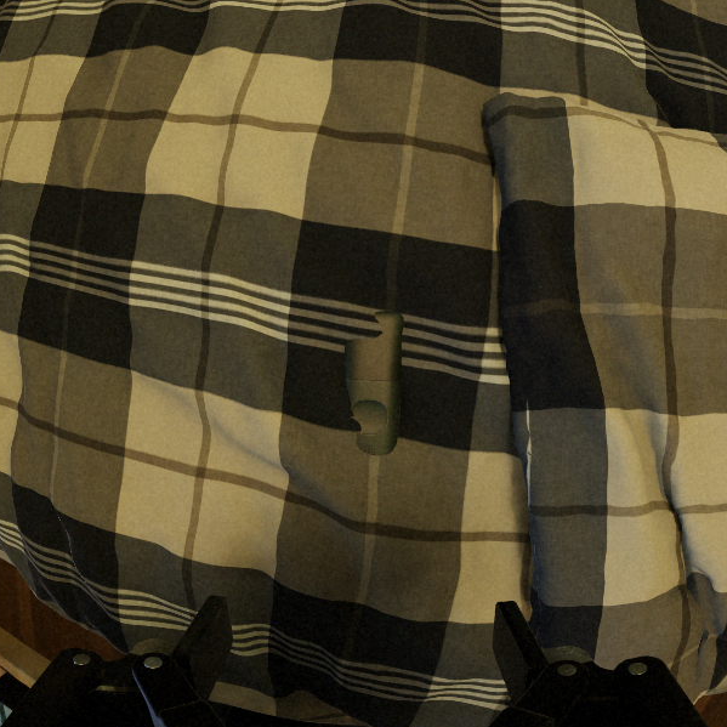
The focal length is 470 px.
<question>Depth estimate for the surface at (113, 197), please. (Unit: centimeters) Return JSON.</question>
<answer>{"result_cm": 37.7}</answer>
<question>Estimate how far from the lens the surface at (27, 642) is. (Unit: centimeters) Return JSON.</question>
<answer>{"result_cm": 113.9}</answer>
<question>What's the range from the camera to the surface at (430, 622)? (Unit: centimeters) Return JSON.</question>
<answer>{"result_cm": 35.7}</answer>
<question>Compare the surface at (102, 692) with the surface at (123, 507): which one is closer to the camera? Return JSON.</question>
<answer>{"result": "surface at (102, 692)"}</answer>
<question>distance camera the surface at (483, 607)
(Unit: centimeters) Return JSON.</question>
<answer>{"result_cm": 36.3}</answer>
